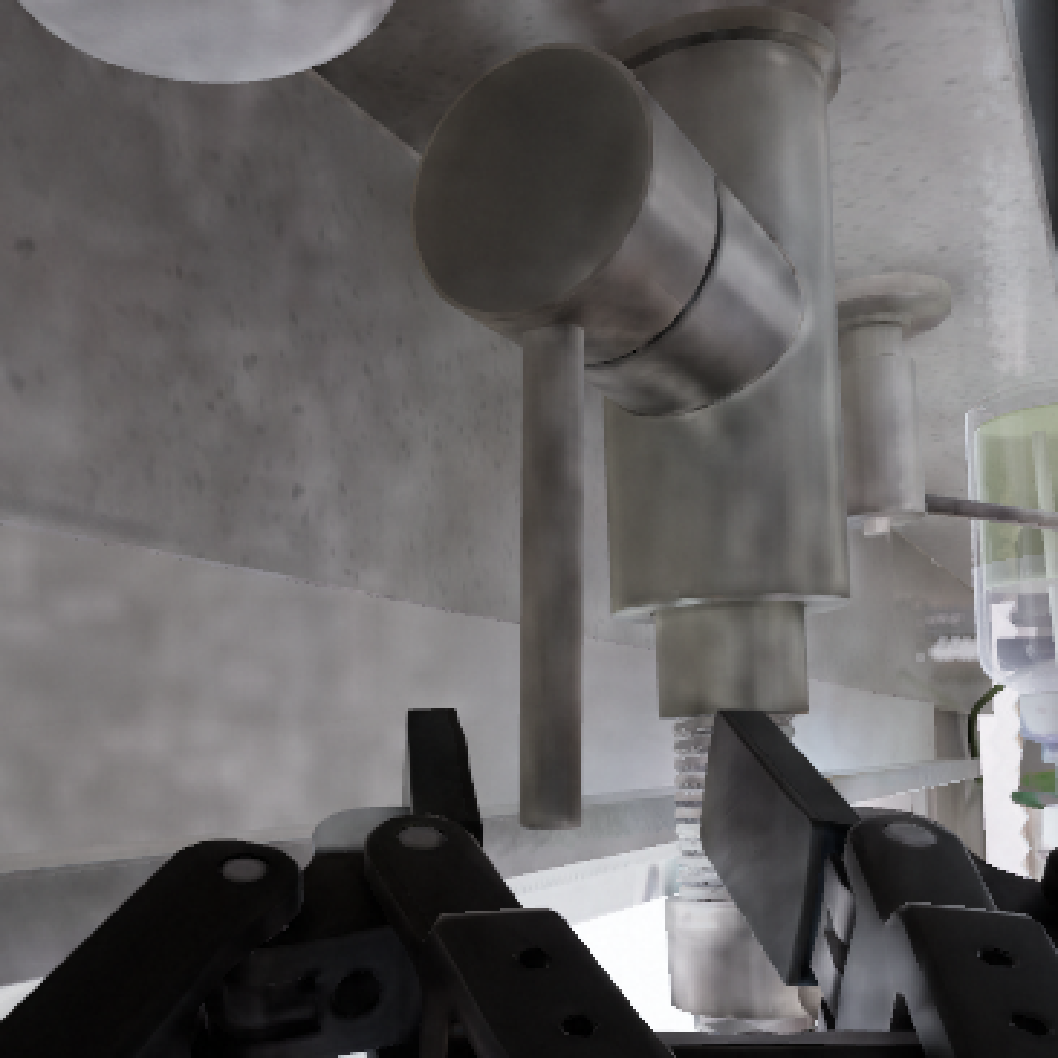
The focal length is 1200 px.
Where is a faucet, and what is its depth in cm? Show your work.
Location: (753, 429)
Opposite edges: (604, 456), (843, 451)
Apparent size = √((843 - 604)² + (456 - 451)²) = 239 px
Real size ≈ 4.7 cm
Depth = focal length · real size / apparent size = 1200 · 4.7 / 239 = 23.6 cm
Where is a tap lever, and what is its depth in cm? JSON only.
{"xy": [562, 255], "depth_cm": 18.2}
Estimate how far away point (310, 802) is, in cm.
24.5
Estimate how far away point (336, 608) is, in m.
0.26
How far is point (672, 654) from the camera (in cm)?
24.7
